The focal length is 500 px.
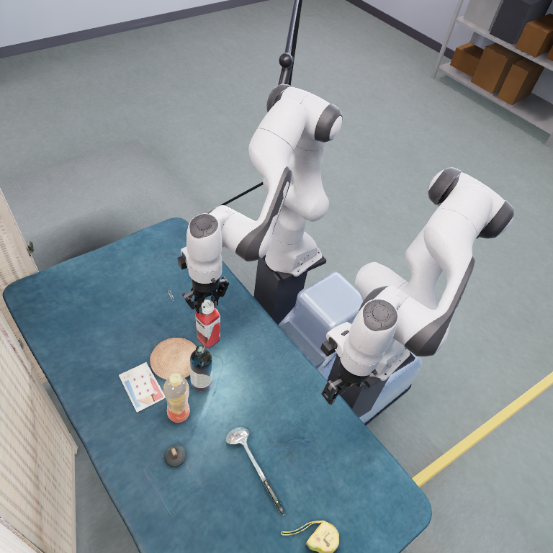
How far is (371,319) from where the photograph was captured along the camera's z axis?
3.240 feet

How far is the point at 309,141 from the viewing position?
1.470m

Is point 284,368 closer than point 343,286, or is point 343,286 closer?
point 284,368

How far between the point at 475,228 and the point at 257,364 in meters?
0.815

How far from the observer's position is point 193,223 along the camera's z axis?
119.8 centimetres

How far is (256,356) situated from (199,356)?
0.895 feet

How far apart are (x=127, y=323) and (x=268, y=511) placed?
2.449 ft

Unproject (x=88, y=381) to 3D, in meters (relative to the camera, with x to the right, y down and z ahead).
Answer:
(-0.572, 0.321, 1.523)

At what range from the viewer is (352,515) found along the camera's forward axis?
1356 millimetres

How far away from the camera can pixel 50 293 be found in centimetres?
171.6

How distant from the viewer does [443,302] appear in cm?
106.6

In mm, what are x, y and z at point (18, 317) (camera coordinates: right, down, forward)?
(-846, 136, 1641)

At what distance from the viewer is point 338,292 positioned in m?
1.816

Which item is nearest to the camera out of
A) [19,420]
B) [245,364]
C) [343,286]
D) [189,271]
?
[189,271]

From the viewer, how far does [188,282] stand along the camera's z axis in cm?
181.0

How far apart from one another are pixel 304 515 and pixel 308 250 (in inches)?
35.59

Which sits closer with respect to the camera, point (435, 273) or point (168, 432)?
point (435, 273)

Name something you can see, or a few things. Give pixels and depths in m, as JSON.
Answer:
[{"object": "silver ladle", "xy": [235, 435], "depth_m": 1.422}, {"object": "yellow tape measure", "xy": [323, 536], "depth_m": 1.282}, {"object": "dark brown bottle", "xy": [201, 373], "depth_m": 1.455}, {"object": "red juice bottle", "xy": [207, 335], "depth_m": 1.506}, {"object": "round dark grey lid", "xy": [179, 457], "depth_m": 1.393}, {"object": "fruit drink bottle", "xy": [177, 397], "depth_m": 1.340}]
